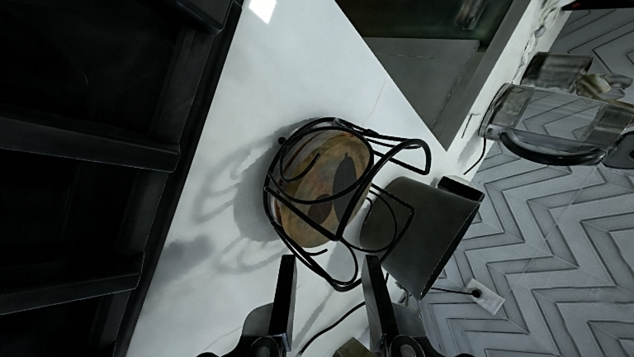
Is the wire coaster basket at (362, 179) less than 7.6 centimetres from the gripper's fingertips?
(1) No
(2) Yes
2
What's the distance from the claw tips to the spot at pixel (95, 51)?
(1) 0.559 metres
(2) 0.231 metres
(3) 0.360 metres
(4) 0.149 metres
4
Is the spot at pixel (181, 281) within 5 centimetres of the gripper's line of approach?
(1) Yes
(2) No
2
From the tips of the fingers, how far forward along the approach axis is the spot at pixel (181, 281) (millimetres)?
11 millimetres
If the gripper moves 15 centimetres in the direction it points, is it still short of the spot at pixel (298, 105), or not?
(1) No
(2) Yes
1
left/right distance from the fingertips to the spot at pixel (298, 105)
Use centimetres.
Left: 2.0 centimetres
